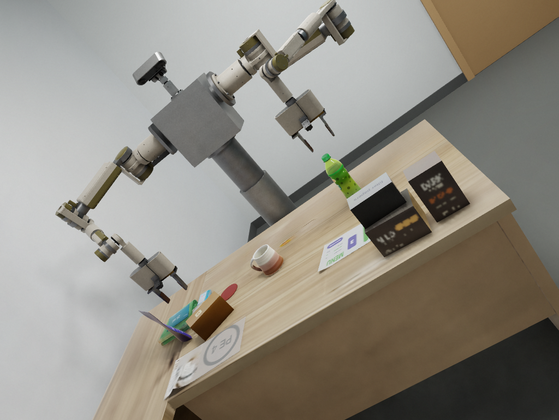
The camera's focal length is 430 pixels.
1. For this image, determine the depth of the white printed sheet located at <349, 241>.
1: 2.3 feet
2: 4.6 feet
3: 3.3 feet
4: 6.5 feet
2
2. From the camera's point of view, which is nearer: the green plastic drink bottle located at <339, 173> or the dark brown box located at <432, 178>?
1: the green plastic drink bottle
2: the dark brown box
2
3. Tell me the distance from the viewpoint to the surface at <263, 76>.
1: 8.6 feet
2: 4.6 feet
2
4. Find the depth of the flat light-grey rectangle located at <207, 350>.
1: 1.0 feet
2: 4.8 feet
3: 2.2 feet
2
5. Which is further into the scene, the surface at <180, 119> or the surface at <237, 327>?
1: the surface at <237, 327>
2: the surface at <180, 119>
2
